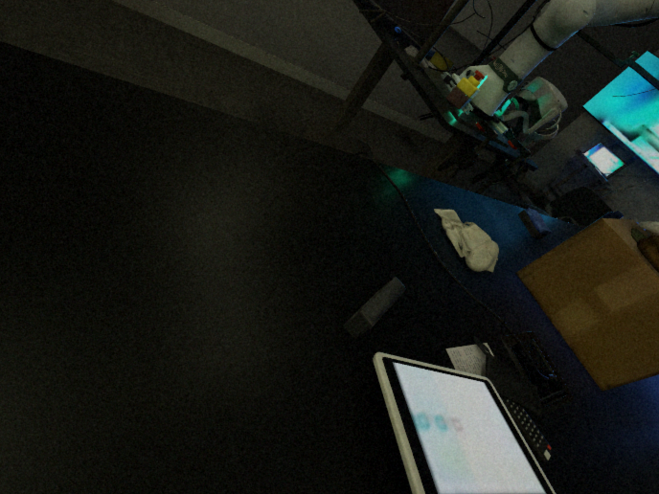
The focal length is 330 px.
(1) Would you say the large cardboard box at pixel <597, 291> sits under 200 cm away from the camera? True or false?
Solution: true
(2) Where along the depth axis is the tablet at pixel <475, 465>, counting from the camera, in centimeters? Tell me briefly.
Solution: The depth is 41.9 cm.
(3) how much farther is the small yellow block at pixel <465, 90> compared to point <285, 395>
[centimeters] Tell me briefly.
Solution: The small yellow block at pixel <465, 90> is farther by 62.3 cm.
